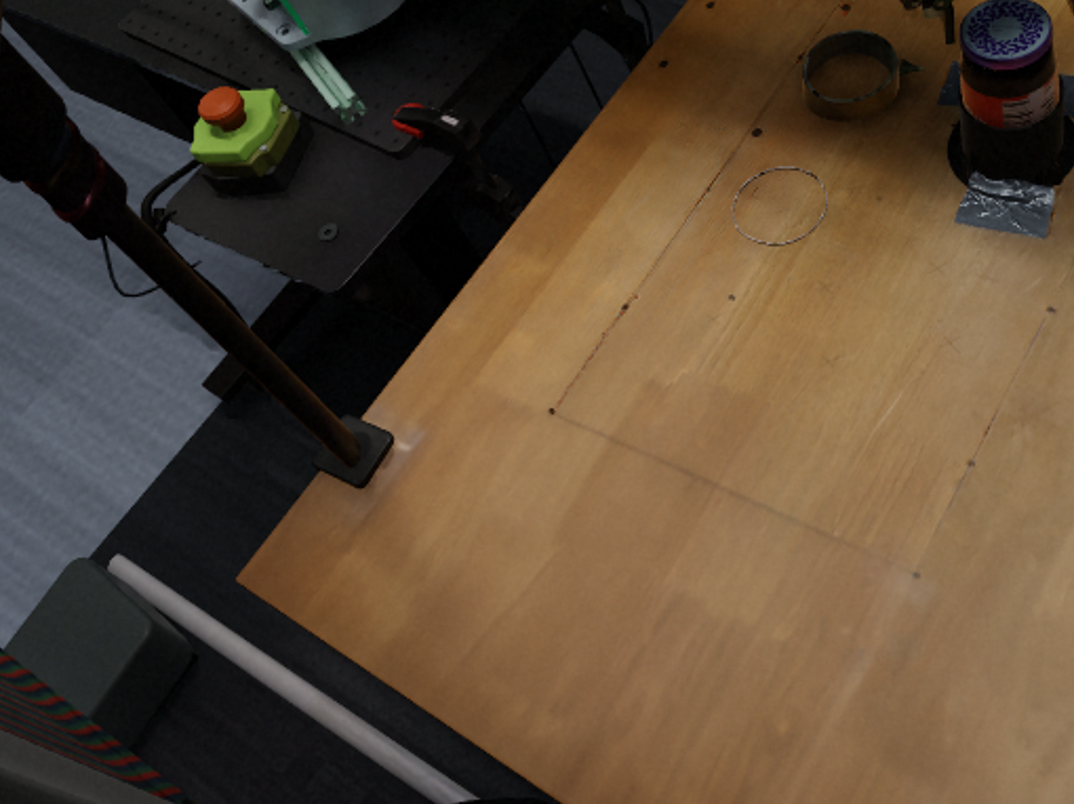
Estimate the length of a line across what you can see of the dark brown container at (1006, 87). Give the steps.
Real span ≈ 7.0 cm
Opposite edges: (962, 92), (1058, 83)
Span in pixels = sqrt((1058 - 962)^2 + (92 - 83)^2) = 96 px
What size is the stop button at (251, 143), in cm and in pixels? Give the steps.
Real span ≈ 9.9 cm
Opposite edges: (249, 195), (254, 90)
Span in pixels = sqrt((254 - 249)^2 + (195 - 90)^2) = 105 px
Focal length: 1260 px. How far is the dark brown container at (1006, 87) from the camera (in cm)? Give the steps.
Depth = focal length * real span / span in pixels = 1260 * 7.0 / 96 = 91.9 cm
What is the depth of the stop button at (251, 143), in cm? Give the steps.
Depth = focal length * real span / span in pixels = 1260 * 9.9 / 105 = 118.8 cm
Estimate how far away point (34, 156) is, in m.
0.67
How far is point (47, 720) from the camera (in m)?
1.58
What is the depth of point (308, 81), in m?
1.26
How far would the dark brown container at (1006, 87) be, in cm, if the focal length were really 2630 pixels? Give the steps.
Depth = focal length * real span / span in pixels = 2630 * 7.0 / 96 = 191.8 cm
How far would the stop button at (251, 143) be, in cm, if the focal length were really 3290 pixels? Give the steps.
Depth = focal length * real span / span in pixels = 3290 * 9.9 / 105 = 310.2 cm
